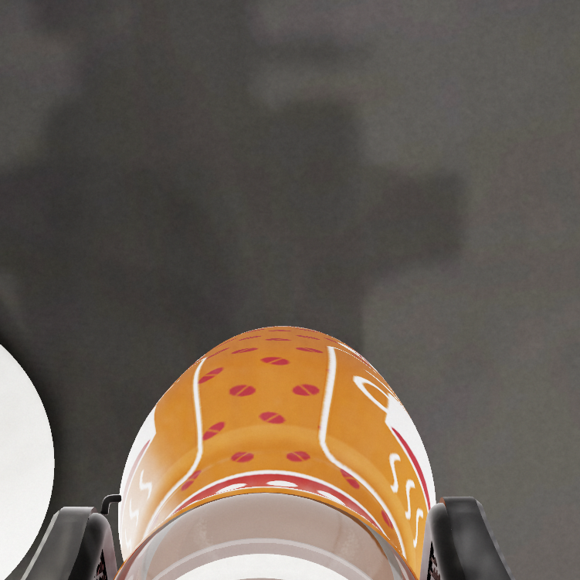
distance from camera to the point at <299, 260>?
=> Roughly 0.274 m from the viewpoint.
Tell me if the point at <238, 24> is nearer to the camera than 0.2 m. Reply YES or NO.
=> NO
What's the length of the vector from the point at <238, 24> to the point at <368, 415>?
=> About 0.160 m, straight-line.
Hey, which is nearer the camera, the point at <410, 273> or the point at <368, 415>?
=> The point at <368, 415> is closest.
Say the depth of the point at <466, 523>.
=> Estimated at 0.103 m.
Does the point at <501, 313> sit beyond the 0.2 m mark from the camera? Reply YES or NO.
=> YES
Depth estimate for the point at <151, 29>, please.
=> Around 0.271 m.
